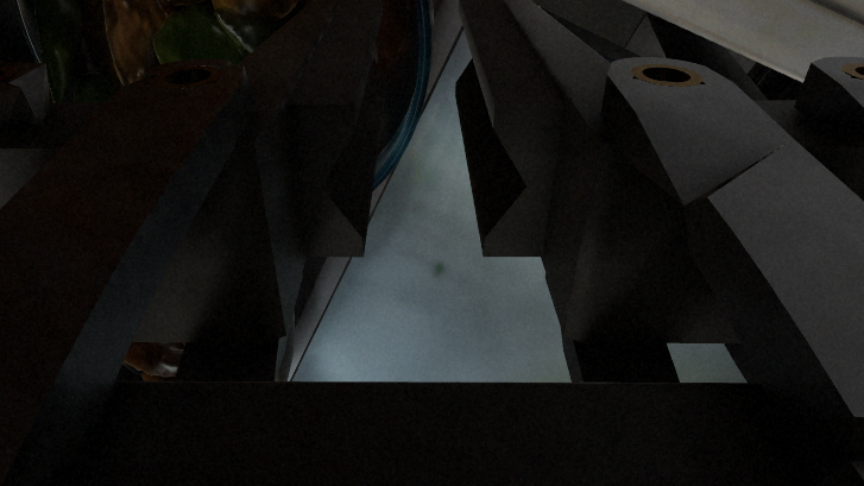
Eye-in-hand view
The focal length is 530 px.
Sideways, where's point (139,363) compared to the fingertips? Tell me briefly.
100 mm to the left, approximately.

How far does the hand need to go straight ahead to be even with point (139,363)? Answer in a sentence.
That'd be 24 mm.

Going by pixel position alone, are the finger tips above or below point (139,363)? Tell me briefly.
The finger tips appear above point (139,363) in the photo.

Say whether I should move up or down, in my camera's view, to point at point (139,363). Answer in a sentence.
Shift down, then it points at point (139,363).

